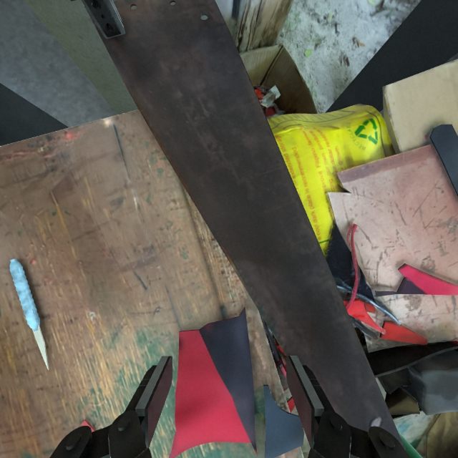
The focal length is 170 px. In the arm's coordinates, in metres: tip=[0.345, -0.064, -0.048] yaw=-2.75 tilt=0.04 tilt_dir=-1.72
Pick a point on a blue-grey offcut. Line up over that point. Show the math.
Blue-grey offcut: at (282, 441)
Where the gripper would land: (228, 332)
Error right in the image ≈ 0.054 m
Error up in the image ≈ -0.108 m
Image right, in the arm's axes = (cos(yaw), sin(yaw)) = (cos(-2.75), sin(-2.75)) = (-0.924, -0.382)
Image up, in the arm's axes = (-sin(yaw), cos(yaw)) = (0.382, -0.924)
Move = error right × image right + error up × image up = 0.054 × (-0.924, -0.382) + (-0.108) × (0.382, -0.924) = (-0.091, 0.079) m
New position = tip + move = (0.345, -0.064) + (-0.091, 0.079) = (0.254, 0.015) m
Distance to move = √((-0.091)² + 0.079²) = 0.121 m
Lined up already (within 0.02 m)? 0.121 ≥ 0.02, so no
